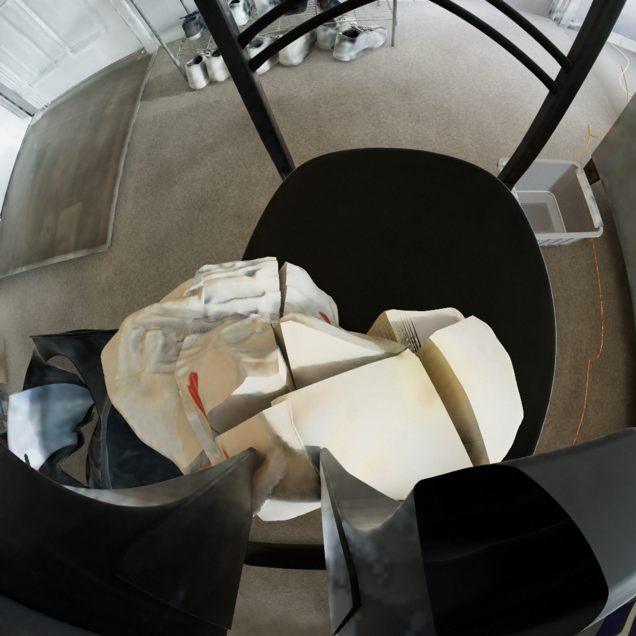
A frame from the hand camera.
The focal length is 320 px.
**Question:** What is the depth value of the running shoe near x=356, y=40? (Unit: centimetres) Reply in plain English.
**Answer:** 88.0 centimetres from the camera.

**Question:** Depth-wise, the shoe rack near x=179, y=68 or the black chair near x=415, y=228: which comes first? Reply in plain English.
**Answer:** the black chair

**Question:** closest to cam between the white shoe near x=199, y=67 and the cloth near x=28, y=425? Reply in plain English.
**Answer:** The cloth is nearer the lens.

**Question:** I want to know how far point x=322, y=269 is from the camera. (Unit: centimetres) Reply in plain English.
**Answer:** It's roughly 40.7 centimetres from the lens.

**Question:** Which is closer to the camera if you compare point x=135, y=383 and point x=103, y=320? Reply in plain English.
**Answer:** Point x=135, y=383 is nearer the lens.

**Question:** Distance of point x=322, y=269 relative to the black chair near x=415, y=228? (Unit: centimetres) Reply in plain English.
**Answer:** 13.3 centimetres

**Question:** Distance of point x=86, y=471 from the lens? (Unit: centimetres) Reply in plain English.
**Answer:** Point x=86, y=471 sits about 51.9 centimetres away.

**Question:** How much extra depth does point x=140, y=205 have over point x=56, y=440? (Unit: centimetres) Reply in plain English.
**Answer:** Point x=140, y=205 is farther by 58.2 centimetres.

